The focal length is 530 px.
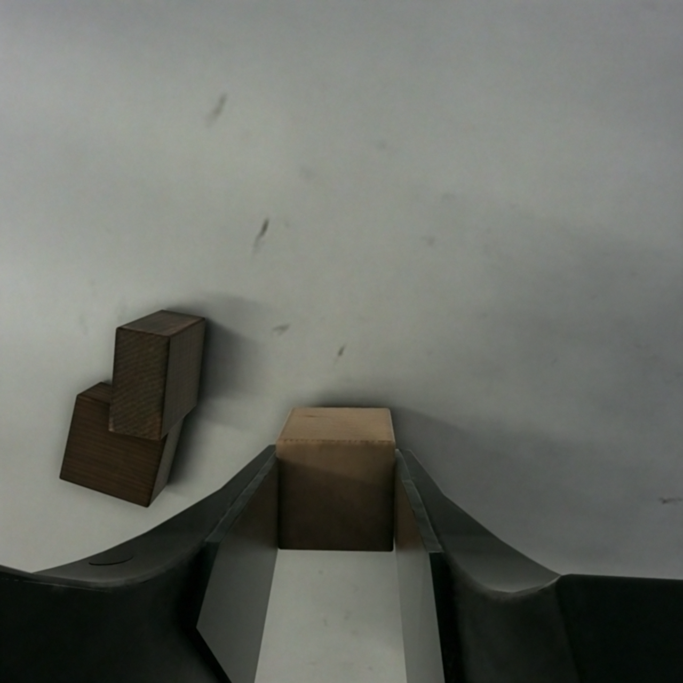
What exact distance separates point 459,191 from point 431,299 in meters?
0.032

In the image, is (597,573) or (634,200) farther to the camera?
(597,573)

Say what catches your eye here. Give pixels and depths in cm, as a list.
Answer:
- light wooden cube (321, 443): 13.3 cm

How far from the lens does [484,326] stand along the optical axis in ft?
0.535

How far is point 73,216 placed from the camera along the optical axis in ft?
0.543

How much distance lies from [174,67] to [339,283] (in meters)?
0.078

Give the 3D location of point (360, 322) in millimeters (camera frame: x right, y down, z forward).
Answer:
(6, -6, 166)

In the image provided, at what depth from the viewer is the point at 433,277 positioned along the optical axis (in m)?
0.161

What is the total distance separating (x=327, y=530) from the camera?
0.447 feet

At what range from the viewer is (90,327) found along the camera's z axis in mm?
173

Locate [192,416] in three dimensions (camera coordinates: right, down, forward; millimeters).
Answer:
(-49, 25, 177)

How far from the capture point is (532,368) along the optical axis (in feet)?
0.540

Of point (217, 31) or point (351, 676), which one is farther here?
point (351, 676)

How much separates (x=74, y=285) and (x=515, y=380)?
14.2 cm

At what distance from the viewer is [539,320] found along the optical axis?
6.35 inches

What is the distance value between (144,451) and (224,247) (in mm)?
67

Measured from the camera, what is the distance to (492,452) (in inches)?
6.75

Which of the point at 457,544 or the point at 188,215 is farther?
the point at 188,215
